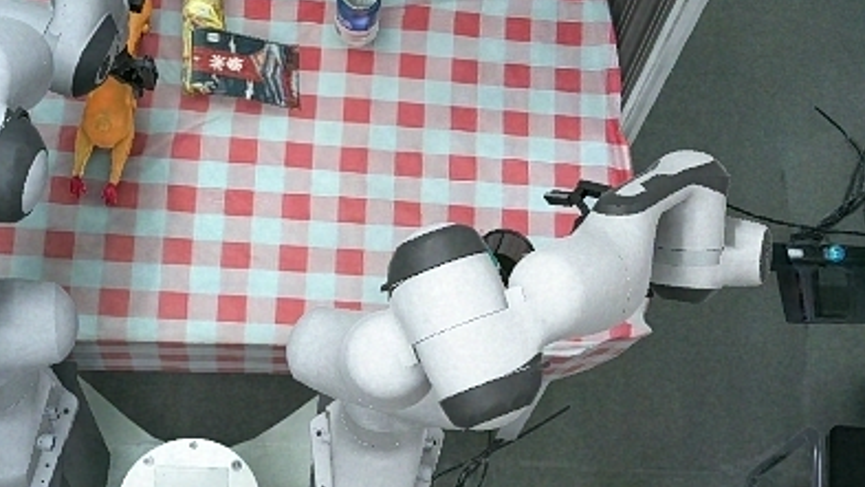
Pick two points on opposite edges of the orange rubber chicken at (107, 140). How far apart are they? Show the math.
Actual size ≈ 7.7 cm
Opposite edges: (77, 132), (131, 147)
Size in pixels = √((131 − 77)² + (147 − 132)²) = 56 px
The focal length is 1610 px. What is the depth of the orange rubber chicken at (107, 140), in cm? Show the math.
Distance = focal length × actual size ÷ size in pixels = 1610 × 7.7 ÷ 56 = 221.4 cm
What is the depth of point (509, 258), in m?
2.410
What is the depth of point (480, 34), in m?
2.518
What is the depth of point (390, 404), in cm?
172.1
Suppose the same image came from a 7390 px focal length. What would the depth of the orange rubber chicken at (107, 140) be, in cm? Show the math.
Distance = focal length × actual size ÷ size in pixels = 7390 × 7.7 ÷ 56 = 1016.1 cm
